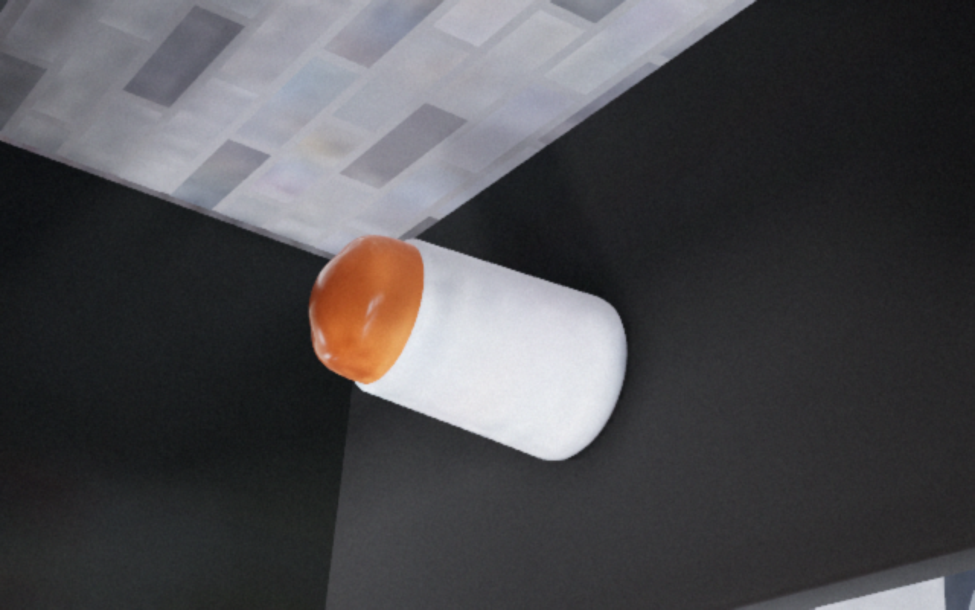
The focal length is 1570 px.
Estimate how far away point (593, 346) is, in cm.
30.3
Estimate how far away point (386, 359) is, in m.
0.289
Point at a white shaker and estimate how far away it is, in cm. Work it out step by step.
Pixel: (524, 374)
Edge pixels: (310, 291), (619, 394)
Apparent size = √((619 − 310)² + (394 − 291)²) = 326 px
True size ≈ 6.3 cm
Distance = focal length × true size / apparent size = 1570 × 6.3 / 326 = 30.3 cm
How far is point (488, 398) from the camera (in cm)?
29.7
